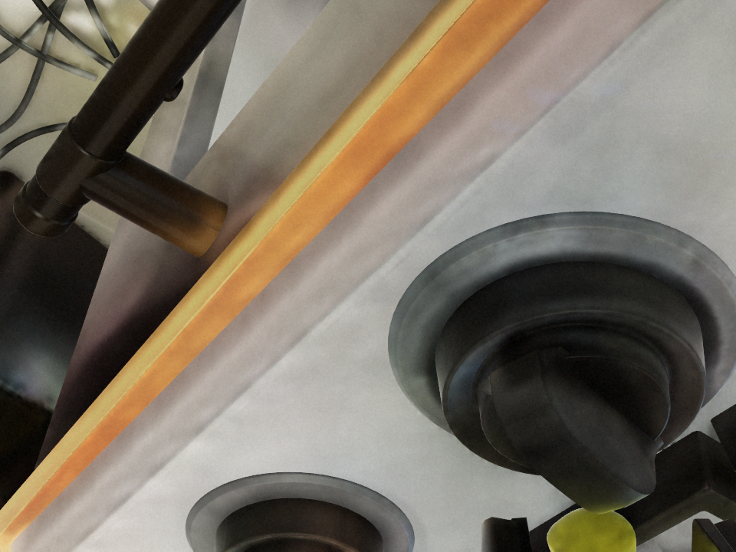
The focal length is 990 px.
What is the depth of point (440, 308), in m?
0.160
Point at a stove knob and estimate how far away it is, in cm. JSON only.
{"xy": [560, 363], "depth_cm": 14.8}
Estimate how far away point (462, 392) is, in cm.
16.2
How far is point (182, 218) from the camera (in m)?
0.246
